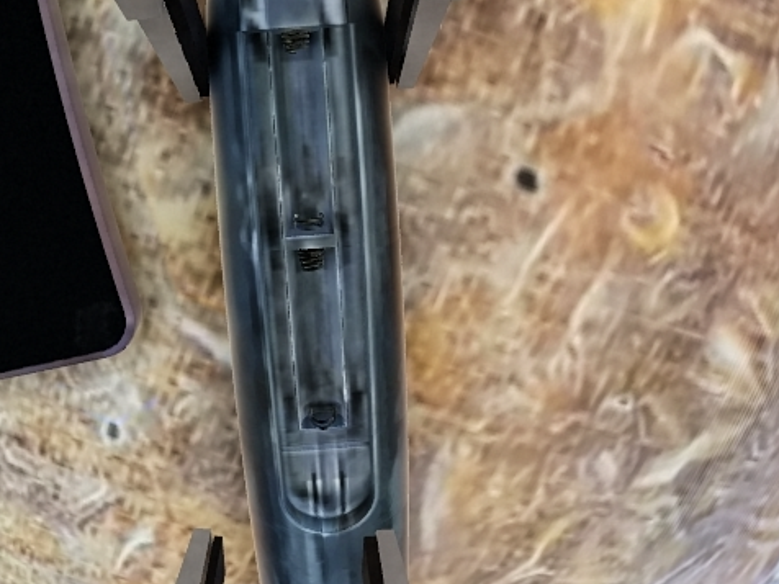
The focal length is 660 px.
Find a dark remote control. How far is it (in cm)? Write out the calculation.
Location: (329, 162)
Endpoints: (229, 339), (403, 326)
Size in pixels = sqrt((403 - 229)**2 + (339 - 326)**2) = 174 px
True size ~ 4.3 cm
Depth = focal length * true size / size in pixels = 660 * 4.3 / 174 = 16.3 cm
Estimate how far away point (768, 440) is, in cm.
18.9
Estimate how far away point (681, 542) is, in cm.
19.5
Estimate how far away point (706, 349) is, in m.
0.181
